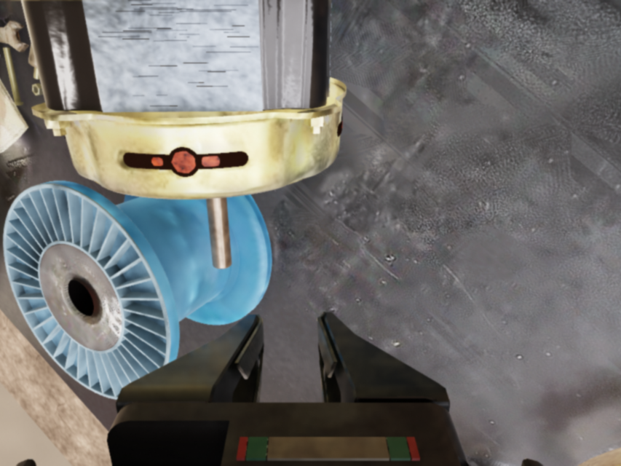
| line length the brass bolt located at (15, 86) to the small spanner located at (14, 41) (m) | 0.034 |
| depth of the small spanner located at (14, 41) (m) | 0.342 |
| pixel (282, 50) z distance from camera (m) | 0.156 |
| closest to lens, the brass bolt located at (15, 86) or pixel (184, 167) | pixel (184, 167) |
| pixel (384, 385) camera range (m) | 0.105 |
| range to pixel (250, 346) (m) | 0.136 |
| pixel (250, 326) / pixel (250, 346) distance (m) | 0.022 |
